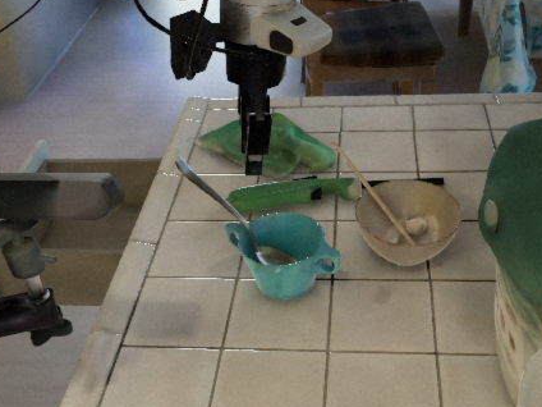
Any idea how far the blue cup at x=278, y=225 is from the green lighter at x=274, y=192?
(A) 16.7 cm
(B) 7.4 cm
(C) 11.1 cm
(C) 11.1 cm

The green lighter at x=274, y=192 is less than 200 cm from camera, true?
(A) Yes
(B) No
(A) Yes

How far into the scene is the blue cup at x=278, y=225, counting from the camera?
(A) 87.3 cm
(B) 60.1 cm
(A) 87.3 cm

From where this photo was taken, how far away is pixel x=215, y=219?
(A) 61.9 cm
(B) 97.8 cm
(B) 97.8 cm

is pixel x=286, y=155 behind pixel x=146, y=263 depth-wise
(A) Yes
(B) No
(A) Yes

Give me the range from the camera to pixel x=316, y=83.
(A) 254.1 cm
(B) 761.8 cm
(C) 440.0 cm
(A) 254.1 cm

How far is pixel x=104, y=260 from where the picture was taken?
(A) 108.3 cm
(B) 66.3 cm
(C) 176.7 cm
(A) 108.3 cm

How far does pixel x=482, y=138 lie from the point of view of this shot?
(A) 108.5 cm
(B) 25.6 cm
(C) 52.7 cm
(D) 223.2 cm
(A) 108.5 cm

